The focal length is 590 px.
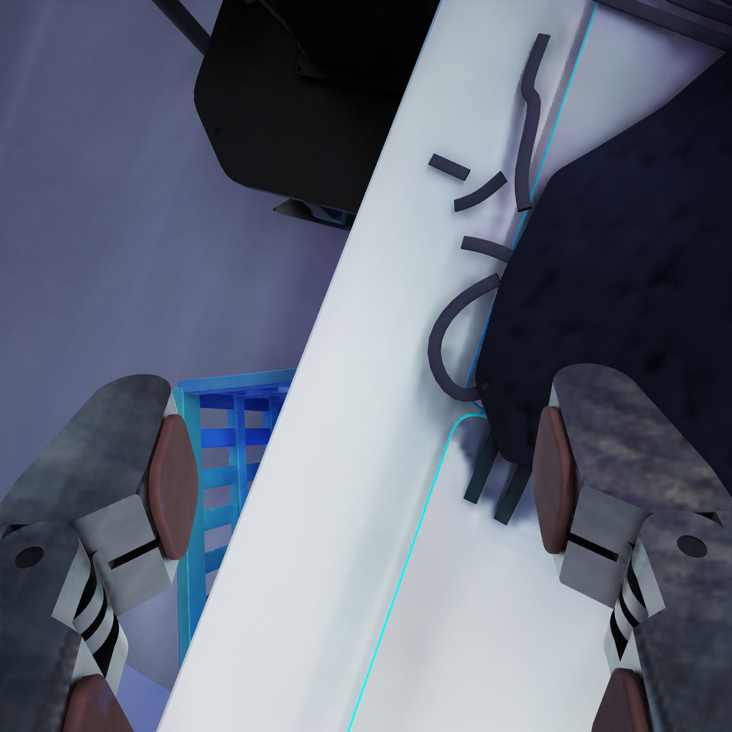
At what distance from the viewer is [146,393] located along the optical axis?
15.4cm

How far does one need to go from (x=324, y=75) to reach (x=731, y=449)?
789 millimetres

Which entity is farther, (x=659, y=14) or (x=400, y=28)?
(x=400, y=28)

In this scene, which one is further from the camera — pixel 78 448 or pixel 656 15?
pixel 656 15

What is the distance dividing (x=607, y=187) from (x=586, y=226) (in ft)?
0.055

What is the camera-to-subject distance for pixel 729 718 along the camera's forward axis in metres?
0.083

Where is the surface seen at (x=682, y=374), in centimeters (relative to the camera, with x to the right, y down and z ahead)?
(11.9, 0.3, 22.2)

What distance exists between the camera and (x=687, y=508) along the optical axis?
0.116 metres

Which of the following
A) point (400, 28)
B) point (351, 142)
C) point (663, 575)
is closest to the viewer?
point (663, 575)

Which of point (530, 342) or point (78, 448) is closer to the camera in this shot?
point (78, 448)

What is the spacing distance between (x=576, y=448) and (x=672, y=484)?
0.020 m

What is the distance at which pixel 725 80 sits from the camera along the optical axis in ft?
0.743

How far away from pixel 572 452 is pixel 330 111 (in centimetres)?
81.7

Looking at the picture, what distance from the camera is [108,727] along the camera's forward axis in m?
0.099

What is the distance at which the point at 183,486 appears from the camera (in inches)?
5.93

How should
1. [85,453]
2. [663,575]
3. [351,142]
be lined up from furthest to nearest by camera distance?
[351,142] > [85,453] > [663,575]

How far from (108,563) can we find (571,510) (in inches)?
4.02

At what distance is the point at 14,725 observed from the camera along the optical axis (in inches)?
3.37

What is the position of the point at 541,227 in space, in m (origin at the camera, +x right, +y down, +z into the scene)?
(0.075, -0.060, 0.253)

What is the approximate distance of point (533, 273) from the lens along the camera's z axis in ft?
0.811

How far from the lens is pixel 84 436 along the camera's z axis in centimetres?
14.0

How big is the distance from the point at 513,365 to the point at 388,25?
645 mm

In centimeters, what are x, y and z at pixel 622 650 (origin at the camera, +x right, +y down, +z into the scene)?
(5.2, 5.8, 12.0)
